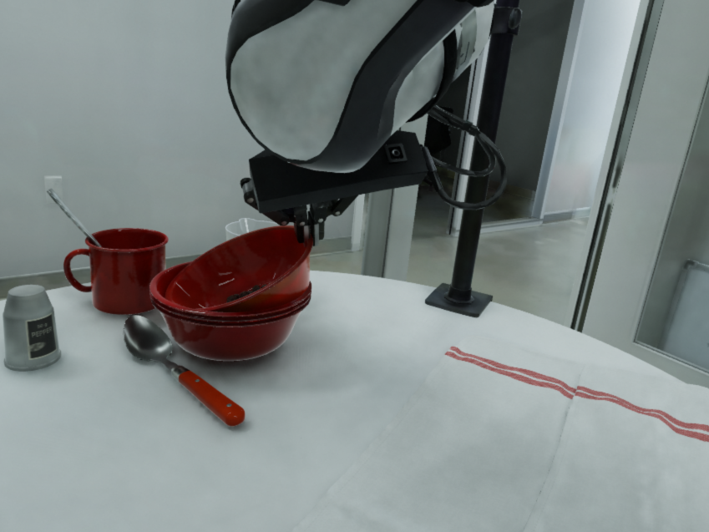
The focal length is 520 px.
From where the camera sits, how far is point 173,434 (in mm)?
427

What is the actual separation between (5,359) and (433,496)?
401mm

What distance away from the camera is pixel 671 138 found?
56.85 inches

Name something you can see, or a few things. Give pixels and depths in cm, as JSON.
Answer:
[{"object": "grey pepper pot", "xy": [38, 331], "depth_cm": 48.8}, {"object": "red mug", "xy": [131, 261], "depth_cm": 59.3}, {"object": "red bowl", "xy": [269, 333], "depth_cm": 51.8}, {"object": "red-handled spoon", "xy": [139, 339], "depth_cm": 54.3}]

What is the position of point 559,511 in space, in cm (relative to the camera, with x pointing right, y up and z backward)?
(14.8, -17.7, -37.6)

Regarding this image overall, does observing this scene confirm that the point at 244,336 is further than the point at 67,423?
Yes

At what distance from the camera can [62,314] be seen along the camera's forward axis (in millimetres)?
603

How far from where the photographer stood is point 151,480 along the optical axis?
37.9 cm

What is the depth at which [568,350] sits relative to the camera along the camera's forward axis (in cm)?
62.6

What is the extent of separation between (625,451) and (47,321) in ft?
1.730

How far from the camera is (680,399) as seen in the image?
0.530 m

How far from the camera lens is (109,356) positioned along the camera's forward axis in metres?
0.529

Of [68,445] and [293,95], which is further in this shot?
[68,445]

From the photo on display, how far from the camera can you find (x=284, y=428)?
0.444 m

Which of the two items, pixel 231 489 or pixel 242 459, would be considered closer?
pixel 231 489

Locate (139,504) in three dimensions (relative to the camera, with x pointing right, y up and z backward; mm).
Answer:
(-142, -157, -359)

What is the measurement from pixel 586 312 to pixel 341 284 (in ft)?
4.254

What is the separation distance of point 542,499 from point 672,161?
1.402m
